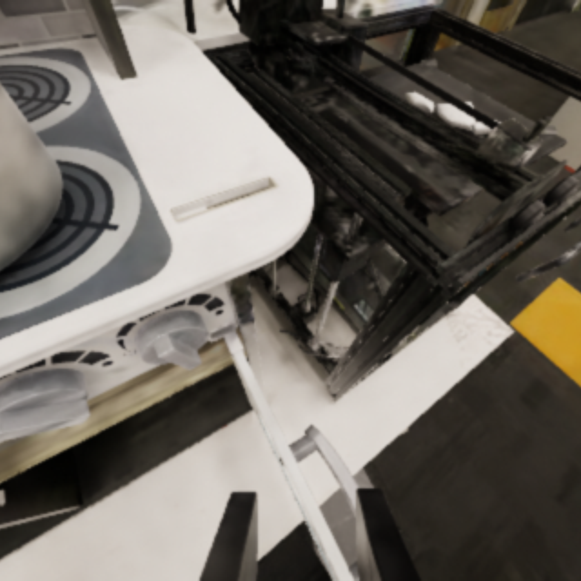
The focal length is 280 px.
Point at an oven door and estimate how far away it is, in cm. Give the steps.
Location: (267, 423)
Edge pixels: (279, 463), (327, 441)
Apparent size = sqrt((327 - 279)^2 + (463 - 441)^2) = 53 px
Actual size: about 3.8 cm
Depth = focal length * actual size / apparent size = 280 * 3.8 / 53 = 20.1 cm
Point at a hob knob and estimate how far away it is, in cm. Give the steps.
Location: (51, 402)
Edge pixels: (30, 374), (43, 432)
Apparent size = sqrt((43 - 30)^2 + (432 - 374)^2) = 59 px
Actual size: about 3.1 cm
Depth = focal length * actual size / apparent size = 280 * 3.1 / 59 = 14.7 cm
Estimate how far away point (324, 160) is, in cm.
24.7
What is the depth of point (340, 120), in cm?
34.3
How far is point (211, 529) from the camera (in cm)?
48.7
